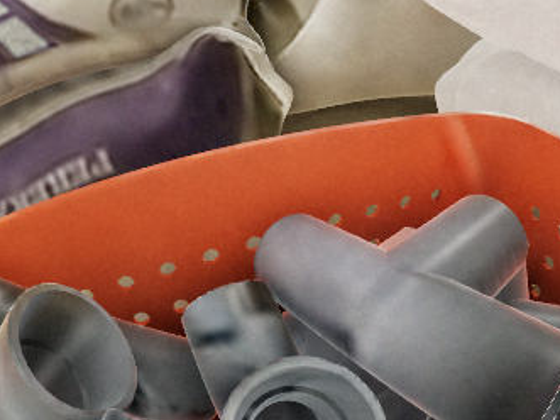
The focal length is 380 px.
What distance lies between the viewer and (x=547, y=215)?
0.325 ft

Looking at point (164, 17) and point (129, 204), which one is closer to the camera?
point (129, 204)

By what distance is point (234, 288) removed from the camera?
8.7 cm

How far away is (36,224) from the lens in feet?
0.272

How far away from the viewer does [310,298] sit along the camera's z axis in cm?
7.9

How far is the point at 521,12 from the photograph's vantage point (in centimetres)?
10.1

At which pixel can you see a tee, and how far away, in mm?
(73, 363), 67 mm

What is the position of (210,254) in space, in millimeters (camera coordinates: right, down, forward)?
(-36, 22, 196)

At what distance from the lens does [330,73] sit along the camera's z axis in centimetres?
25.1

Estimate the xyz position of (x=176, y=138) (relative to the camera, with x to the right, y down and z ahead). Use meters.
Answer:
(-0.062, -0.043, 0.221)

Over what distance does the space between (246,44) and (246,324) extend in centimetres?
16.9

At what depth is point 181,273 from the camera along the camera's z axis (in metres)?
0.101

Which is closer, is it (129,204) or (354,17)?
(129,204)

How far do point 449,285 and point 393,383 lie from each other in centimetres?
2.0

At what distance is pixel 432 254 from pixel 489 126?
6.6 cm

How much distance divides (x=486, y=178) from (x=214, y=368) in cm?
10.4

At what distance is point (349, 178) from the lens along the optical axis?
0.347 ft

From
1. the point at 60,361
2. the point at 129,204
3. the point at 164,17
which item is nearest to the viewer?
the point at 60,361
